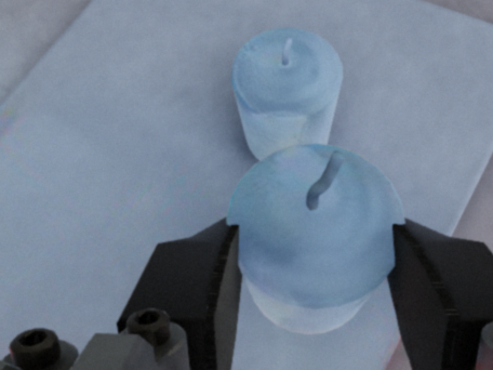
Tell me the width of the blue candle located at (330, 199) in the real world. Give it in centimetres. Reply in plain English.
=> The blue candle located at (330, 199) is approximately 3.8 centimeters in width.
